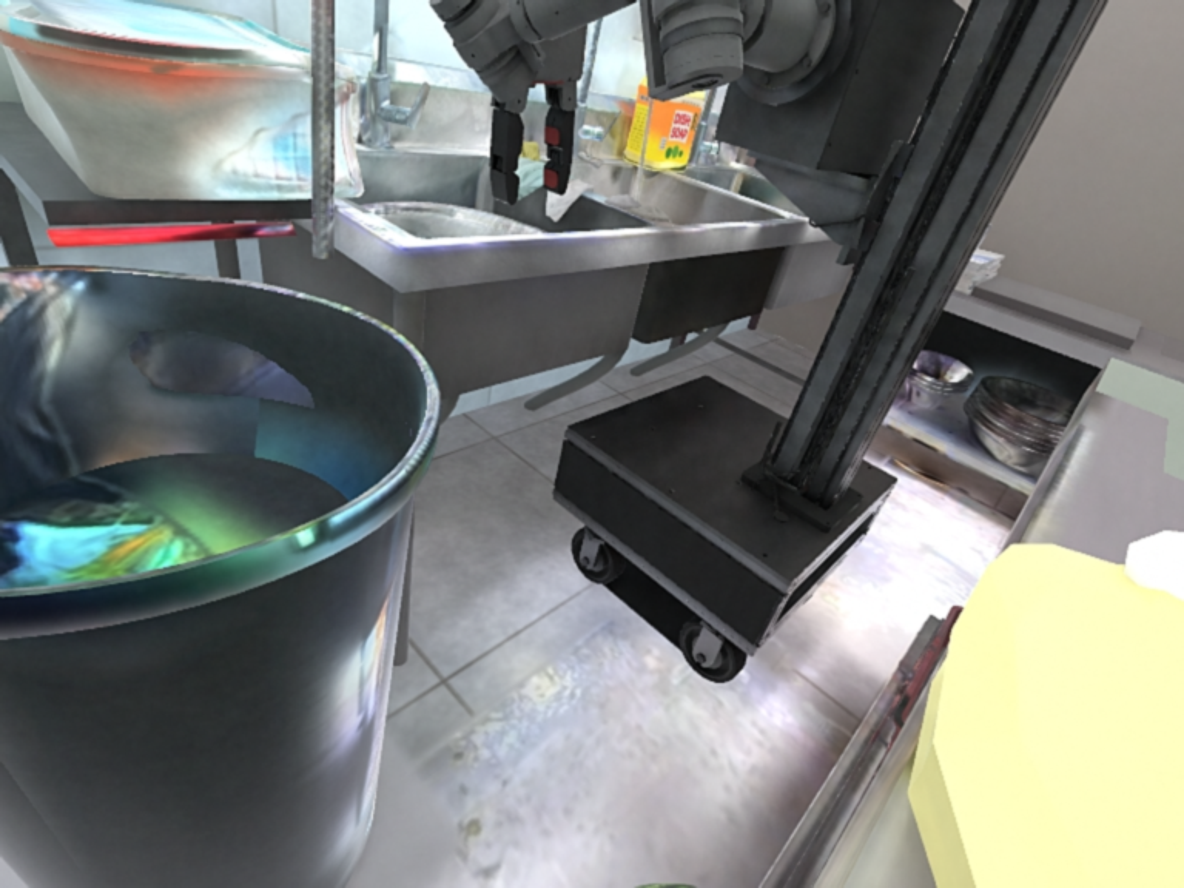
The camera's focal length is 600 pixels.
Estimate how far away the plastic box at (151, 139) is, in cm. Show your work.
True size: about 13.9 cm
Edge pixels: (144, 198), (162, 60)
Size in pixels = sqrt((162 - 144)^2 + (198 - 60)^2) = 139 px
Distance = focal length * true size / size in pixels = 600 * 13.9 / 139 = 60.0 cm
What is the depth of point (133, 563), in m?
0.601
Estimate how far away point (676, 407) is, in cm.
136.3
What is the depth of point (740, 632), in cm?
103.8
